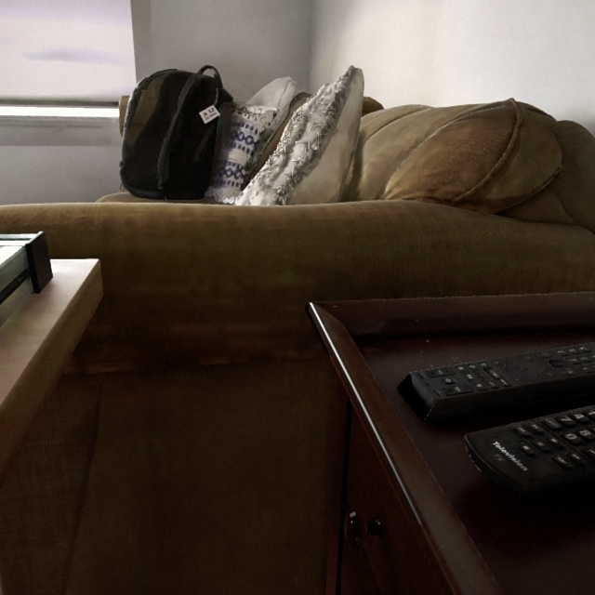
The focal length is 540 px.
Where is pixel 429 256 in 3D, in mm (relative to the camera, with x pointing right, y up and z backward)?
(167, 53, -689)

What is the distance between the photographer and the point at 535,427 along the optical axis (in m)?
0.311

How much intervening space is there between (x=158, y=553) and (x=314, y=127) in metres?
0.691

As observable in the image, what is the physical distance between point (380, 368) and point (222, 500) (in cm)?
47.9

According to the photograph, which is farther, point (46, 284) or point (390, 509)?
point (46, 284)

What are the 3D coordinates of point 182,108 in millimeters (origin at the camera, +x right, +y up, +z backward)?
(-365, 602, -1726)

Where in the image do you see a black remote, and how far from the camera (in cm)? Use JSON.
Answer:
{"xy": [508, 459], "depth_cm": 28.5}

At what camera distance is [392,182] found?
827 millimetres

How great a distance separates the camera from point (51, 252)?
23.83 inches

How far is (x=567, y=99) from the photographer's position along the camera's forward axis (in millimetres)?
920

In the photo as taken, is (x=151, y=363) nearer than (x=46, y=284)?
No

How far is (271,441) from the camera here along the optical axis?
2.574 feet

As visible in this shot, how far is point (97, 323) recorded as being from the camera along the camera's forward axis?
0.619 meters

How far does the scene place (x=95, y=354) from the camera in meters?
0.646

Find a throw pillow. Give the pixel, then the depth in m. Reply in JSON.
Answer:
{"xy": [310, 145], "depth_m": 0.857}

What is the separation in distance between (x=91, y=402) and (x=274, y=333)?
0.258 meters

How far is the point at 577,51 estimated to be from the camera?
89.1cm

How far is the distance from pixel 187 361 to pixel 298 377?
6.24 inches
